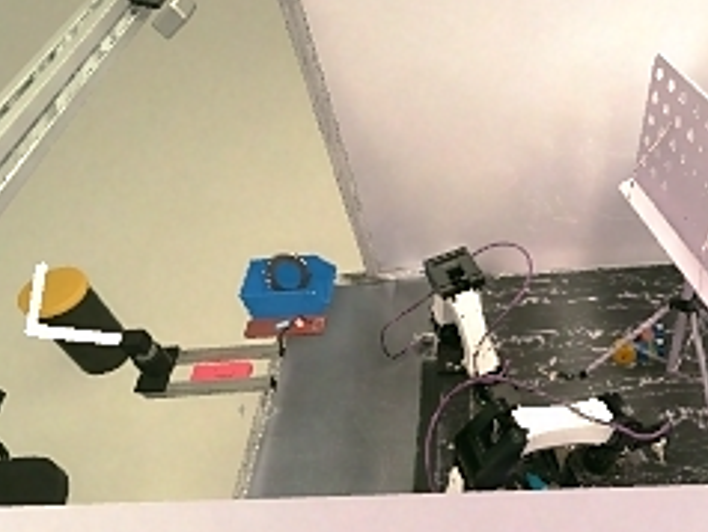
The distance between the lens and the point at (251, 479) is 1.47 metres.
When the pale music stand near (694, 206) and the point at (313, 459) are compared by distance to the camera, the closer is the pale music stand near (694, 206).
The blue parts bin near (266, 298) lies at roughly 1.80 metres from the camera.
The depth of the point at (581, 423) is 0.93 metres.
